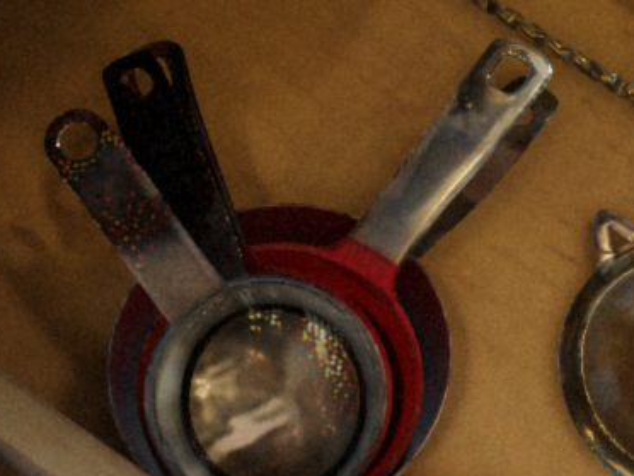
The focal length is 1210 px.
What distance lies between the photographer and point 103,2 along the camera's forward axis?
39.2 cm

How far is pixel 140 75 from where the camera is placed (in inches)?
15.11

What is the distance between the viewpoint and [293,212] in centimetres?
32.7

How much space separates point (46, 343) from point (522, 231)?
0.485 ft

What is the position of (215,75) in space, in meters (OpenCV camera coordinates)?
(-0.033, -0.052, 0.386)

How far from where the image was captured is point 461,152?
325 mm

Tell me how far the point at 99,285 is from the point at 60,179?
1.44 inches

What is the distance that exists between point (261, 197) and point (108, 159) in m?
0.075

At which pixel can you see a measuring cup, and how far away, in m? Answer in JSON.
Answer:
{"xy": [280, 352], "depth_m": 0.323}

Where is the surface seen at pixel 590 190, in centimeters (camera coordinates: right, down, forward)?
(8.6, -1.5, 38.2)

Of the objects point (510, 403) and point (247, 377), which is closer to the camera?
point (247, 377)

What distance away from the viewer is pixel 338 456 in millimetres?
319

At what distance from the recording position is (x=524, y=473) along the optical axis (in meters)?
0.351

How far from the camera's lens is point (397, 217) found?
319 mm

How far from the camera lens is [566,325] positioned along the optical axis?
362mm

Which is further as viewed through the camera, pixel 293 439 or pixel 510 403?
pixel 510 403

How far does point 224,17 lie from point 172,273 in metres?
0.120
